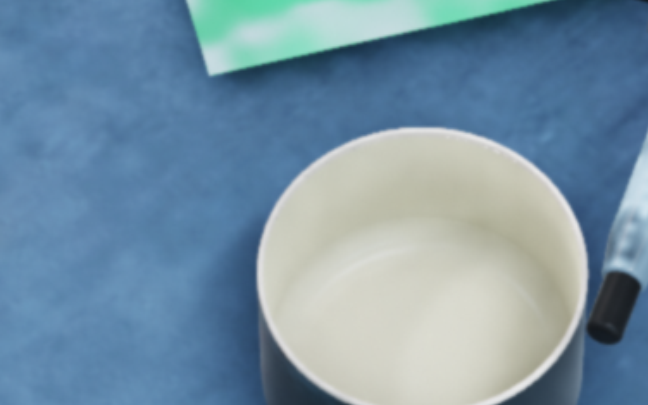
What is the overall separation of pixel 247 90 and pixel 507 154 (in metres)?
0.074

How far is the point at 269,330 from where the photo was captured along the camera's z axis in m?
0.690

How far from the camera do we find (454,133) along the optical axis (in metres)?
0.708

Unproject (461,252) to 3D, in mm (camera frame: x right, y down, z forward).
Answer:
(25, 9, 737)

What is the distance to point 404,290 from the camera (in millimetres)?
734

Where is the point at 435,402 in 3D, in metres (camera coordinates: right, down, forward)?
(0.020, 0.036, 0.722)

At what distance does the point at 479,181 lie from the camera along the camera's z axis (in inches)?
28.31

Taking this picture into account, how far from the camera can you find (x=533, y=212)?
0.716 m

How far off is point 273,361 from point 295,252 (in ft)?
0.101

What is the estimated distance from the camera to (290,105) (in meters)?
0.760

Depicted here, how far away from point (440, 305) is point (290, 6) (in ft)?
0.233

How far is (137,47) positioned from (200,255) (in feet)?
0.154

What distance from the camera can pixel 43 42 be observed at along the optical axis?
768 millimetres

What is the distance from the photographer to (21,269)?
744mm

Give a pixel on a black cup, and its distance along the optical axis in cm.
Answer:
(431, 235), 73.7 cm
